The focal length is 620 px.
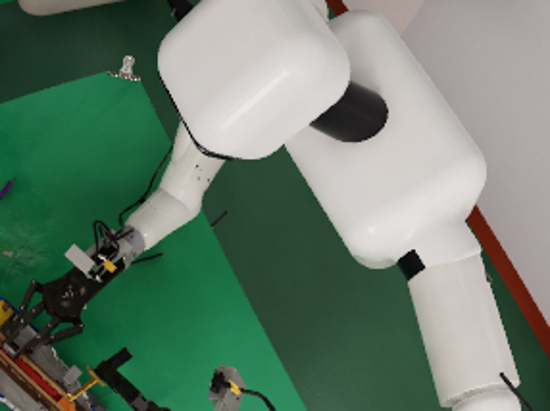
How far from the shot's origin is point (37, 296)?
1.09 m

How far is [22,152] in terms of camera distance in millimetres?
1231

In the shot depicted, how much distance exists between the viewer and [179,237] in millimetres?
1237

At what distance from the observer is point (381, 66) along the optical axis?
738mm

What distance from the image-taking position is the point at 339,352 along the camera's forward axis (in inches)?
78.45

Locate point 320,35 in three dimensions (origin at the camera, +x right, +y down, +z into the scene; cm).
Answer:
(3.6, -14.9, 52.7)

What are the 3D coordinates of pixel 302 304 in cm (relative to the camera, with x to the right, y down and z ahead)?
(9.2, 33.0, 204.7)

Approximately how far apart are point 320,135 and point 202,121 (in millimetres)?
219

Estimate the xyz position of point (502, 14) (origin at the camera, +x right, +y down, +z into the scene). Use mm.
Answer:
(781, -703, 2033)

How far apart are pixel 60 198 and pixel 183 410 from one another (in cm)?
48.5

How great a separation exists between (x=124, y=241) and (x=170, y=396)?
29.0cm

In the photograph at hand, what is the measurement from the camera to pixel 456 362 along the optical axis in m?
0.63

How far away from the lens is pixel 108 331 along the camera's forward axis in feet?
3.60

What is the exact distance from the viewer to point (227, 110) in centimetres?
53.7

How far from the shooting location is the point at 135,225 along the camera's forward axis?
109.2cm
